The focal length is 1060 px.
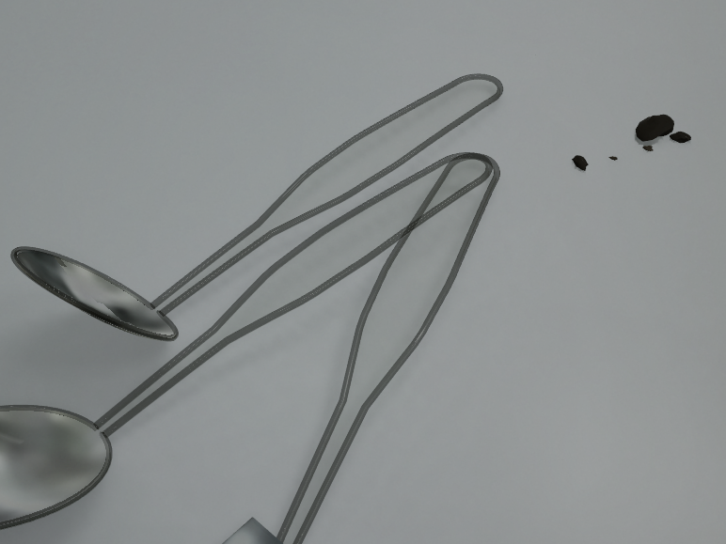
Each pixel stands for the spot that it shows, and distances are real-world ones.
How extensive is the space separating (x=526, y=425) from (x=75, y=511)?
82 millimetres

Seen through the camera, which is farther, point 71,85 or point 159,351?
point 71,85

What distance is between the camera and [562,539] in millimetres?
180

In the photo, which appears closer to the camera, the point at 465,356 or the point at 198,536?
the point at 198,536

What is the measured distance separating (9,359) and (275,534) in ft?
0.22

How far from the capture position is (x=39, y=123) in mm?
263

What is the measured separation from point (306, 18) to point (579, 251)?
11.2cm

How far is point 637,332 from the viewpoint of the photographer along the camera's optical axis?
21.2cm

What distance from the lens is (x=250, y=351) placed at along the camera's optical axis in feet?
0.69

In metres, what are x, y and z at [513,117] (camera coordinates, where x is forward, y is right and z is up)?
(0.260, 0.037, 0.038)

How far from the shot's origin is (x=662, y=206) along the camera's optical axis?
0.778 feet

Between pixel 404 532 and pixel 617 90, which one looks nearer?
pixel 404 532

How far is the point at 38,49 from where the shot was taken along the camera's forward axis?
0.29m

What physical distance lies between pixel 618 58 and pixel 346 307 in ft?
0.36

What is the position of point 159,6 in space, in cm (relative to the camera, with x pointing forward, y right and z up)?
(30.0, -5.8, 7.6)

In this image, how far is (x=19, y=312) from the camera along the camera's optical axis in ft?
0.72

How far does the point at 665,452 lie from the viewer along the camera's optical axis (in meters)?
0.19
